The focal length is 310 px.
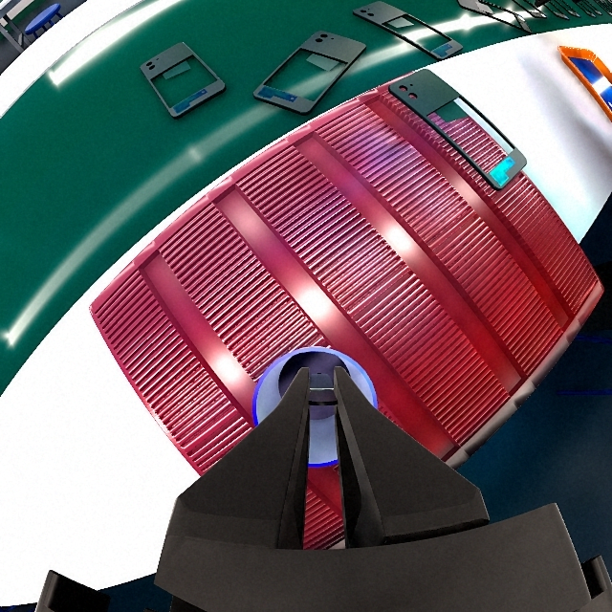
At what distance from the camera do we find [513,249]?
25.4 centimetres

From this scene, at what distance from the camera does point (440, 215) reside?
0.257 metres

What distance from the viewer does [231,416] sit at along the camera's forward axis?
23.6cm

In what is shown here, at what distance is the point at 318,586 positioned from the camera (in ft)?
0.102

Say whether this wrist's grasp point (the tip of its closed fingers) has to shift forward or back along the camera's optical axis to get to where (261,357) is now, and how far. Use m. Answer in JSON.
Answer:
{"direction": "forward", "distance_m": 0.124}

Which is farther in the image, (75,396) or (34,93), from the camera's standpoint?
(34,93)

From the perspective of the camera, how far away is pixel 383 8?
307 millimetres

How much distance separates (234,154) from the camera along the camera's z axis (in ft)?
0.934

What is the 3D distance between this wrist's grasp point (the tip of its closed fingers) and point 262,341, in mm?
139

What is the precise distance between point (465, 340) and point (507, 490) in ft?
3.924

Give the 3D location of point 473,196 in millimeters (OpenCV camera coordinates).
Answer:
(166, -108, 261)

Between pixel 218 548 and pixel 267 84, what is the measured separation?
15.60 inches

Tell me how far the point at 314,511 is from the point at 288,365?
5.20 inches

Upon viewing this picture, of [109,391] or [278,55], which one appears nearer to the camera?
[109,391]

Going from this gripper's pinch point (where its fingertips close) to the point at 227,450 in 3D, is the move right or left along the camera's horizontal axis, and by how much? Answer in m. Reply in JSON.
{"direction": "left", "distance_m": 0.074}

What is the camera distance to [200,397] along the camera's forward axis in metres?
0.238

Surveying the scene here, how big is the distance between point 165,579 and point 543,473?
1520 millimetres

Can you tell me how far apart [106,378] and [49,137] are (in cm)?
38.9

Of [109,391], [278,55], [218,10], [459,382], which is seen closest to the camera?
[459,382]

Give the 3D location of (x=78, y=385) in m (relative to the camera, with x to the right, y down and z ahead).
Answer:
(-0.241, 0.085, 0.258)

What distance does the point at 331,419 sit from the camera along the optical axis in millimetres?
222

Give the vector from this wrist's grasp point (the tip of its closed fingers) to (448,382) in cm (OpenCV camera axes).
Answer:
(11.4, 3.6, 11.8)

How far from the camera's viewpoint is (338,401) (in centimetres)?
9.6

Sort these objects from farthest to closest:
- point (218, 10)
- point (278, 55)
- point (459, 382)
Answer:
point (218, 10), point (278, 55), point (459, 382)

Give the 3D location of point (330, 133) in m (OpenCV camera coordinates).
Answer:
(0.023, -0.166, 0.263)

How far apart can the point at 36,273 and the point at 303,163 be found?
0.346m

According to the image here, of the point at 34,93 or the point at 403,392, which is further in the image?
the point at 34,93
